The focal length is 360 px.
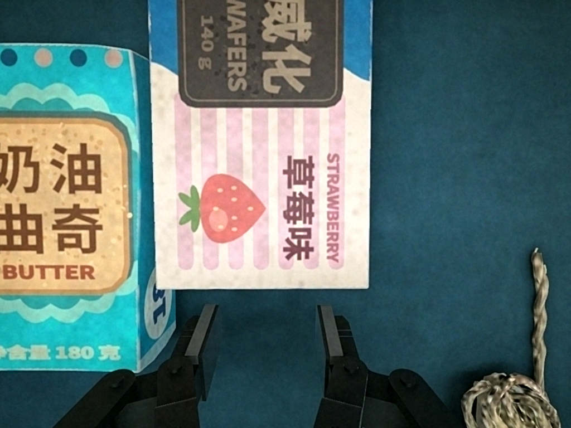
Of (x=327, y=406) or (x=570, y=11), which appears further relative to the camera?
(x=570, y=11)

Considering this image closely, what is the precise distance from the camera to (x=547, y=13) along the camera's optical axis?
0.650 feet

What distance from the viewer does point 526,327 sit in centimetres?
21.1

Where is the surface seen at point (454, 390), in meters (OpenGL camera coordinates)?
(0.101, -0.105, -0.213)

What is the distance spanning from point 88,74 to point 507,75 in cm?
21.4

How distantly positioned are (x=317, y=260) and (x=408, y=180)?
0.273 feet

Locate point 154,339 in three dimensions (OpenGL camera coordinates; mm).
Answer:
(-64, -62, -175)

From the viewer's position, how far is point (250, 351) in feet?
0.691

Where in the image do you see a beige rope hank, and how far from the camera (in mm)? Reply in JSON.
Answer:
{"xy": [521, 405], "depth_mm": 192}

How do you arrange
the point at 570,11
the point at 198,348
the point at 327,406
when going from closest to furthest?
1. the point at 327,406
2. the point at 198,348
3. the point at 570,11

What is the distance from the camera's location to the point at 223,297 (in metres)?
0.208

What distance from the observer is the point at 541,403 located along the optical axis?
188 mm

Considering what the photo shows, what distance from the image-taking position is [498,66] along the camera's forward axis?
200 mm

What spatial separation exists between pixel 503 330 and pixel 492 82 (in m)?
0.144

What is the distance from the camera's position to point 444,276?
0.208m

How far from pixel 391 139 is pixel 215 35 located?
0.357 feet

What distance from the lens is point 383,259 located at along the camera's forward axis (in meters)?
0.207

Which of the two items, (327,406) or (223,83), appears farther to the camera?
(223,83)
